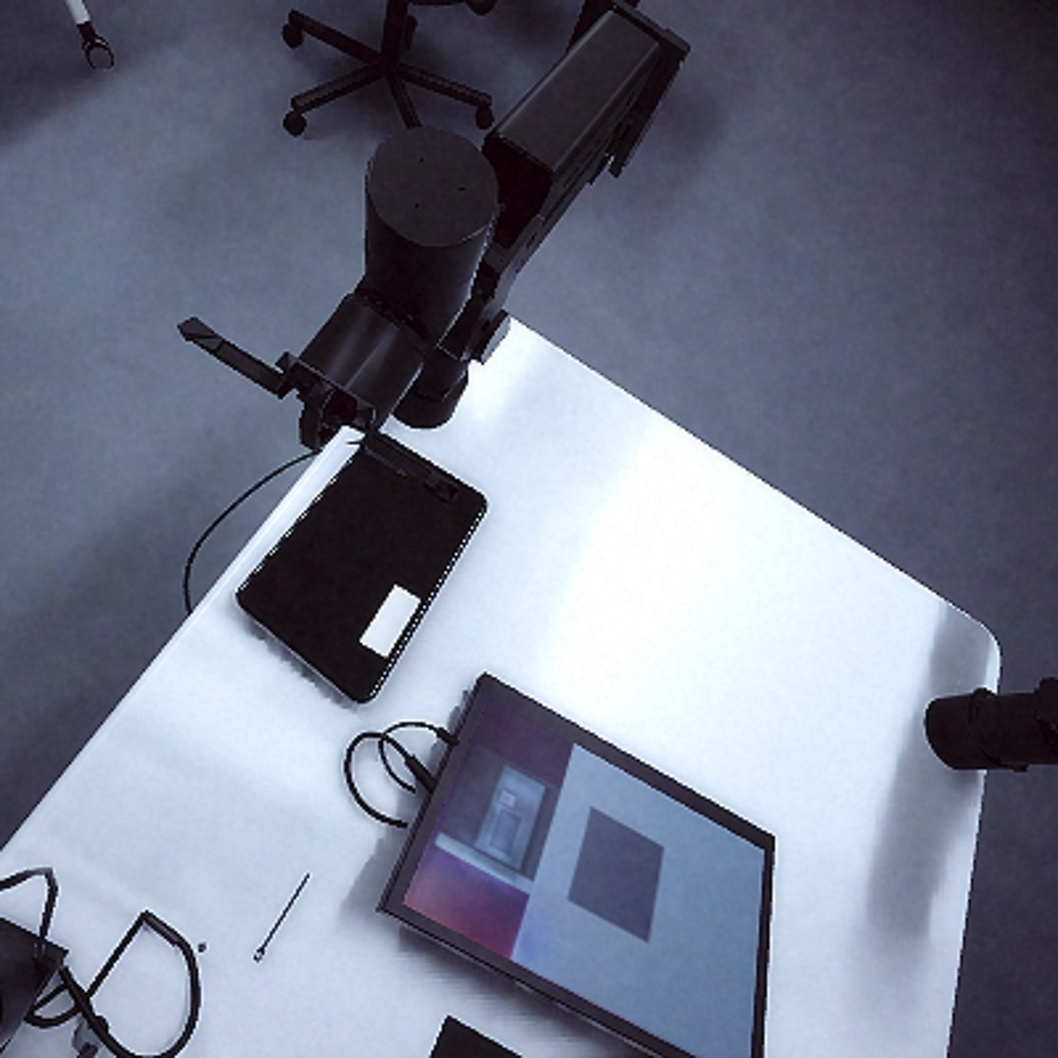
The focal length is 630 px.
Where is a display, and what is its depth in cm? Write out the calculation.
Position in the image: (535, 794)
Edge pixels: (431, 792), (767, 967)
Size in pixels = √((767 − 431)² + (967 − 792)²) = 379 px
Actual size ≈ 27.3 cm
Distance from the camera = focal length × actual size / size in pixels = 630 × 27.3 / 379 = 45.4 cm
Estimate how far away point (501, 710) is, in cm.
48.1
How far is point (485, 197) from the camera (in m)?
0.293
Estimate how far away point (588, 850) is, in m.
0.449
